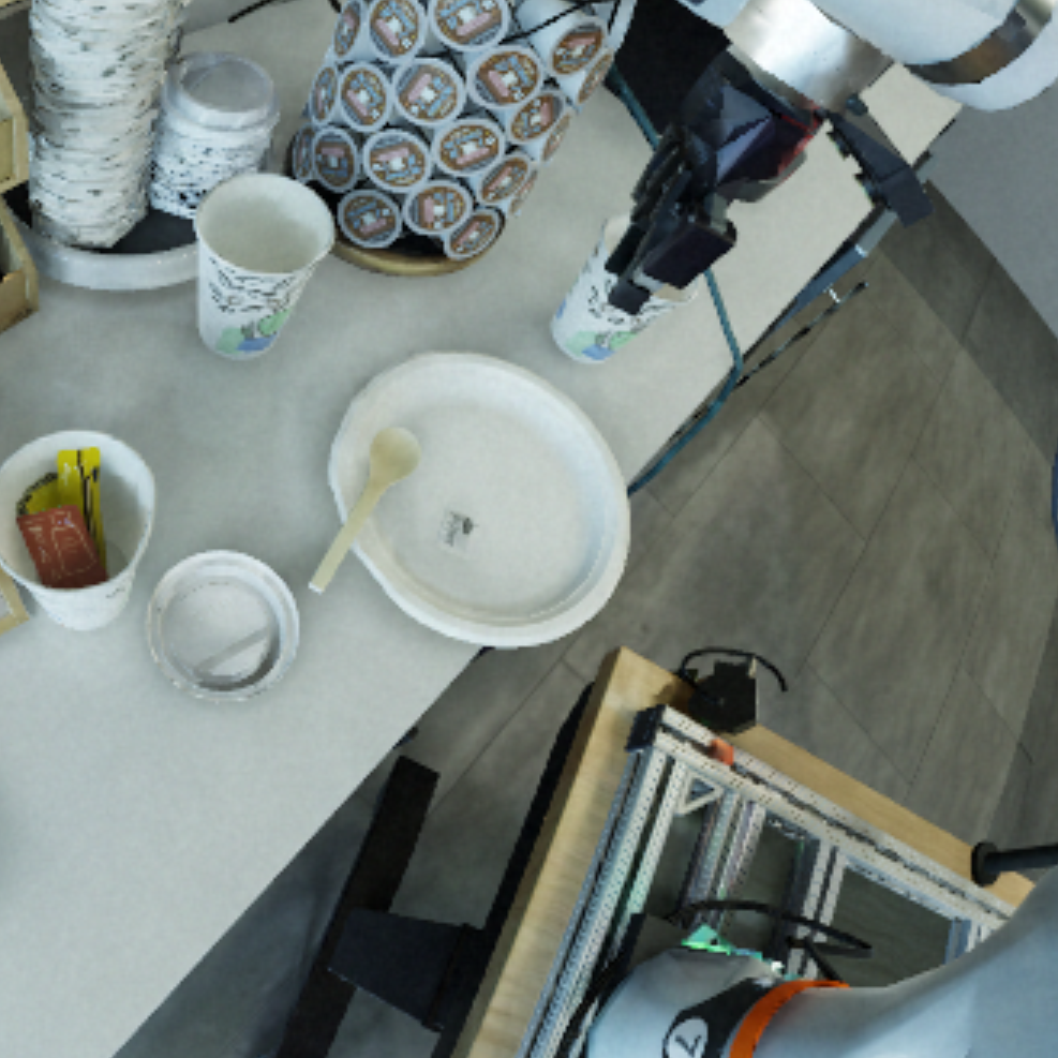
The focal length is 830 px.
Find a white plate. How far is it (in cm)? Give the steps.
Position in the image: (483, 422)
Endpoints: (368, 386), (594, 612)
Apparent size = sqrt((594 - 368)^2 + (612 - 386)^2) = 320 px
True size ≈ 22.2 cm
Depth = focal length * true size / apparent size = 830 * 22.2 / 320 = 57.6 cm
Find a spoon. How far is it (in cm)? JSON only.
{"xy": [397, 448], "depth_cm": 57.2}
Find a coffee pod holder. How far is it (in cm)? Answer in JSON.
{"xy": [432, 27], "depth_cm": 41.7}
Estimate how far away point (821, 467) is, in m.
2.083
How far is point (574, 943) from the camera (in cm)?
58.4
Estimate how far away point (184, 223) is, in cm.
53.6
